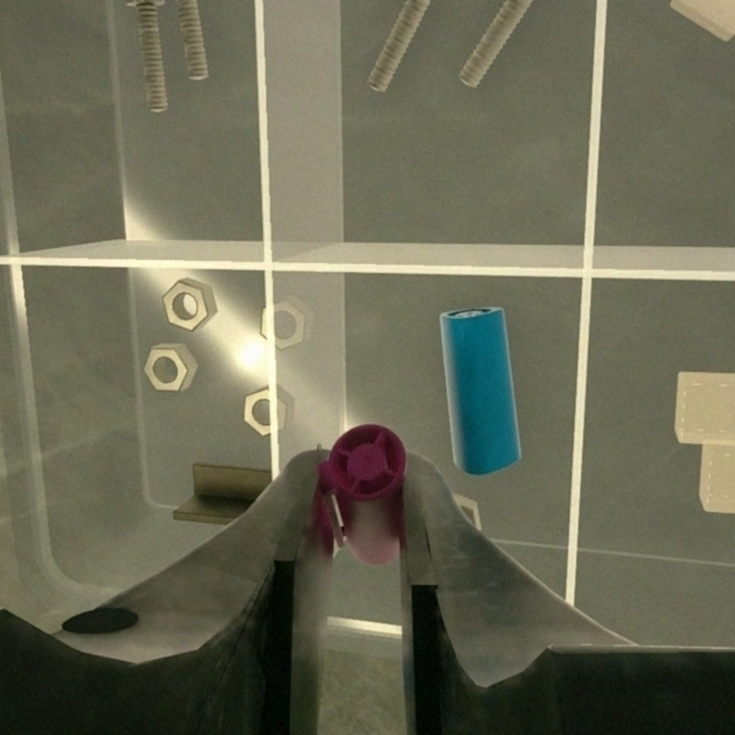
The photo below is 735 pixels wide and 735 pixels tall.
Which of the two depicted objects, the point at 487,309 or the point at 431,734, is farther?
the point at 487,309

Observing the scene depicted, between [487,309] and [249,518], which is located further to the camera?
[487,309]

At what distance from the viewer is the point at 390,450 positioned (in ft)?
0.42

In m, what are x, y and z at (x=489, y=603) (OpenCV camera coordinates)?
(0.012, 0.023, 0.080)

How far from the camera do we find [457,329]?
149mm

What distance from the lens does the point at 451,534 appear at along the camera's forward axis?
0.10m

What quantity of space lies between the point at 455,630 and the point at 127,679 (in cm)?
3.3

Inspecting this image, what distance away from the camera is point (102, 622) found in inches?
2.83

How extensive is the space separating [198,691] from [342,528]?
85mm

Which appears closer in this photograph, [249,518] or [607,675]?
[607,675]

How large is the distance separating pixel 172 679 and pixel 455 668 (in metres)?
0.02

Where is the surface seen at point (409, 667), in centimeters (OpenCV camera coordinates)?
(0.6, 4.1, 11.0)

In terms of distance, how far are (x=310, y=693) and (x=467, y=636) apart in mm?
47

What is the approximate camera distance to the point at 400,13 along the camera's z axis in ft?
0.48

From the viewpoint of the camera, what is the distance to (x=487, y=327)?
15.0cm

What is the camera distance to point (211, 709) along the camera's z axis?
6.6cm

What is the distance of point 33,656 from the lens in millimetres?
37
